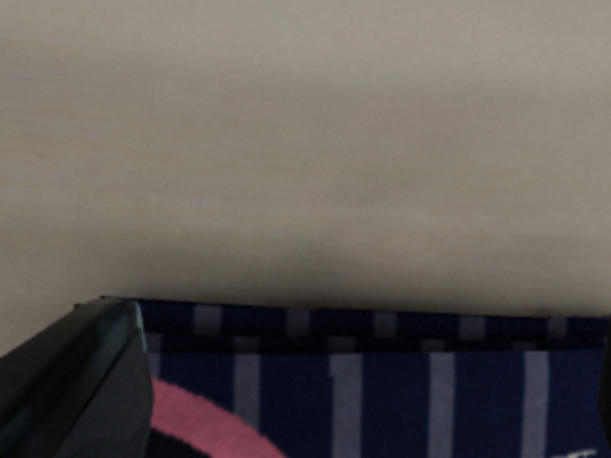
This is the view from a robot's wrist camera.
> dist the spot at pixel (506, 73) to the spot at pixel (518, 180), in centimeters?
3.2 centimeters
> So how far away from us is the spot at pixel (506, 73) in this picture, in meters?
0.211 meters
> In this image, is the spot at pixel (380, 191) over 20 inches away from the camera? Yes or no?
no
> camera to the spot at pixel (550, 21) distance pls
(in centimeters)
20.8 centimeters
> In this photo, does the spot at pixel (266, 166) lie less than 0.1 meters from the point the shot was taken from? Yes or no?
no
